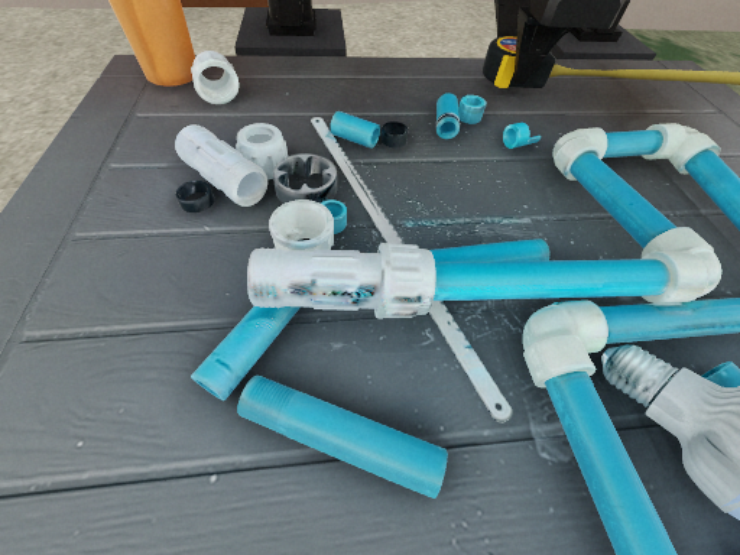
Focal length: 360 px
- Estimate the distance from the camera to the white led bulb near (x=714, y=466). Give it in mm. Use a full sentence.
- The white led bulb near (x=714, y=466) sits 152 mm from the camera.
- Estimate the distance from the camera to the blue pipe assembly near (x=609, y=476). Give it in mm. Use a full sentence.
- The blue pipe assembly near (x=609, y=476) sits 153 mm from the camera.
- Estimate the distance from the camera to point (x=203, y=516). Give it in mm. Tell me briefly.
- Point (x=203, y=516) sits 160 mm from the camera.
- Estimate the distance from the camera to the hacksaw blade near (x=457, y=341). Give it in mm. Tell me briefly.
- The hacksaw blade near (x=457, y=341) sits 216 mm from the camera.
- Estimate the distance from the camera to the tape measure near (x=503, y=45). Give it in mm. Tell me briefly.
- The tape measure near (x=503, y=45) sits 373 mm from the camera.
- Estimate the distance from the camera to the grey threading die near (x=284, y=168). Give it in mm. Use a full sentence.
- The grey threading die near (x=284, y=168) sits 289 mm from the camera.
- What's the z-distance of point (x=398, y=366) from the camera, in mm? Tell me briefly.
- Along the camera's viewing axis, point (x=398, y=366) is 207 mm out.
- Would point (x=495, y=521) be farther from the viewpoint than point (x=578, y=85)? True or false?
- False
